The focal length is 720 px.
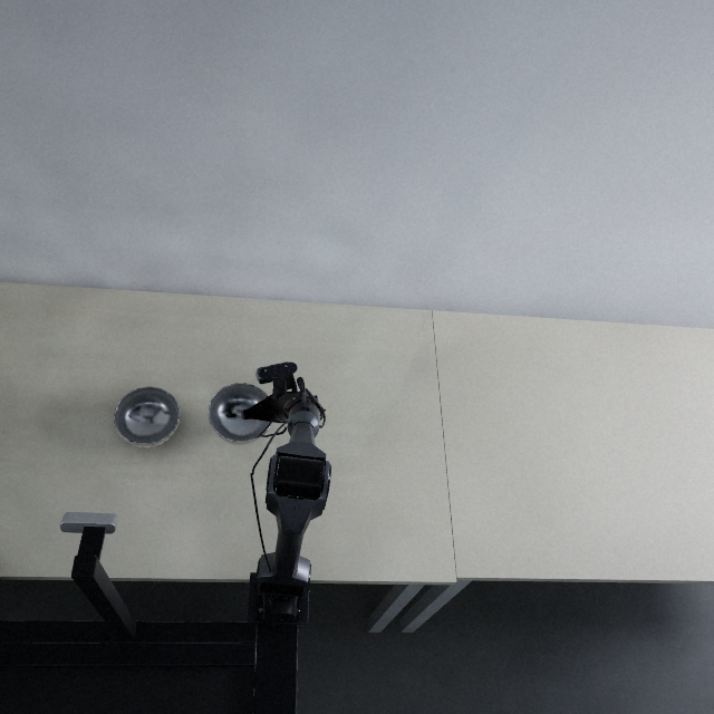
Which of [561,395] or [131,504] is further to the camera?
[561,395]

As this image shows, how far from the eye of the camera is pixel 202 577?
1460 millimetres

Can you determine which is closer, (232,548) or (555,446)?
(232,548)

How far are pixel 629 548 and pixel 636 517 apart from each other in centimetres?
8.1

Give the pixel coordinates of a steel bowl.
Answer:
(152, 411)

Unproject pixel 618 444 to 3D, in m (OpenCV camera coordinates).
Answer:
(0.639, 0.214, 1.763)

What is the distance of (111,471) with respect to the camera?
1544mm

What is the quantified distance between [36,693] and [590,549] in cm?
116.1

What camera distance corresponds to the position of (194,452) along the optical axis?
1.593 m

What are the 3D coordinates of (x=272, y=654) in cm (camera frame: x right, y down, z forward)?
(-16.2, 57.2, 138.8)

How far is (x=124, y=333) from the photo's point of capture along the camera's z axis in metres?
1.720

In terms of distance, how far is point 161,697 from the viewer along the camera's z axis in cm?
134.1

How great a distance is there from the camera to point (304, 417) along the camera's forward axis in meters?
1.267

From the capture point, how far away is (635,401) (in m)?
1.836

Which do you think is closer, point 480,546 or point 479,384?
point 480,546

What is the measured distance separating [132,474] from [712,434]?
140.5 centimetres

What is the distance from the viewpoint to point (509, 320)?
190.8cm

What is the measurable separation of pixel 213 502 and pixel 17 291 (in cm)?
71.9
